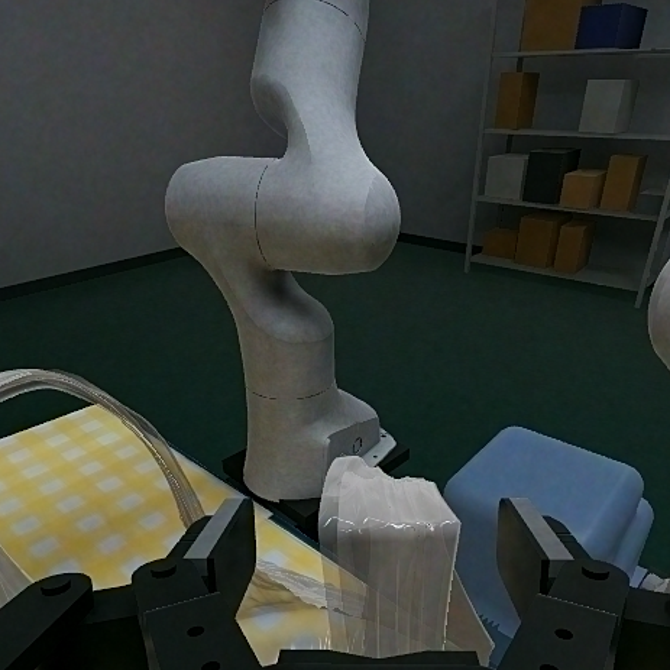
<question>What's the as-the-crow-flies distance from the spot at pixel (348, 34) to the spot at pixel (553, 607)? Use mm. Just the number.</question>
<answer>616</answer>
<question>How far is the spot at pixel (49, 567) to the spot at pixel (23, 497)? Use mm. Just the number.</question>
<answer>154</answer>
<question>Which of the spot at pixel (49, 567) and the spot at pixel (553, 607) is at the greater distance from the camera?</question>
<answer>spot at pixel (49, 567)</answer>
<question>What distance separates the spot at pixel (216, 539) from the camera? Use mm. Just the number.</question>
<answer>119</answer>
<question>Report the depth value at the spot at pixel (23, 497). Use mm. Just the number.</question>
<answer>707</answer>
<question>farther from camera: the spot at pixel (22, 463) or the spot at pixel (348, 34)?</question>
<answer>spot at pixel (22, 463)</answer>
